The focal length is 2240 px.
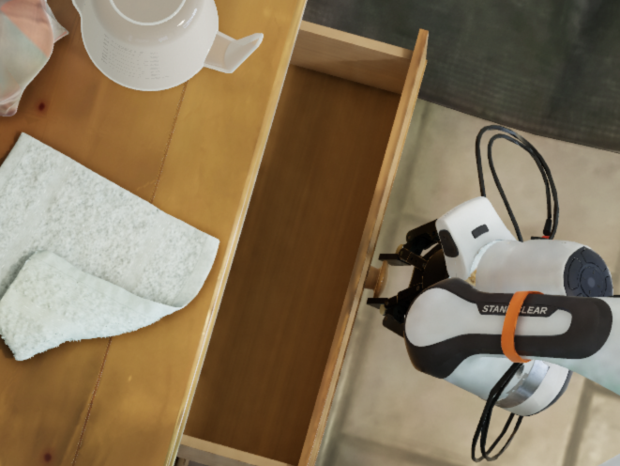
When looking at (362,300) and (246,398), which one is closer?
(246,398)

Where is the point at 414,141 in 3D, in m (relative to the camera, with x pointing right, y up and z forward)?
(0.141, 0.124, 3.037)

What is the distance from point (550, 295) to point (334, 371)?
0.359 metres

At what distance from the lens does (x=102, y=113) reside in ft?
6.978

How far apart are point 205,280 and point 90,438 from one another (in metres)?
0.182

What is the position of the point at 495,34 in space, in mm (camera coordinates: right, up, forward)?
(253, 271, 3065)

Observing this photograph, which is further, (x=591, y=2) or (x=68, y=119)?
(x=591, y=2)

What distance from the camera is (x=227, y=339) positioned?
2.566 meters

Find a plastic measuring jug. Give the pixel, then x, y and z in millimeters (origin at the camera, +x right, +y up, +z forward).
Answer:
[145, 27], at (-148, 184, 2018)

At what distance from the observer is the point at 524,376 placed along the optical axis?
7.290 ft

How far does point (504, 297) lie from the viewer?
2148mm

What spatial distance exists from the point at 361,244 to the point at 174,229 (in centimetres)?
36.7

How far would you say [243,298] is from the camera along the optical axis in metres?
2.576

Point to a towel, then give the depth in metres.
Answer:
[93,242], 2.097 metres

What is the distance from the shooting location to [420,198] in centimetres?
302.2

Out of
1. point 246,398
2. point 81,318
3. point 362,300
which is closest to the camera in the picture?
point 81,318

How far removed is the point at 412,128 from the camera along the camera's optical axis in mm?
3040

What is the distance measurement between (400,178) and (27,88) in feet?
3.220

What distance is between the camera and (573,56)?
306.4 cm
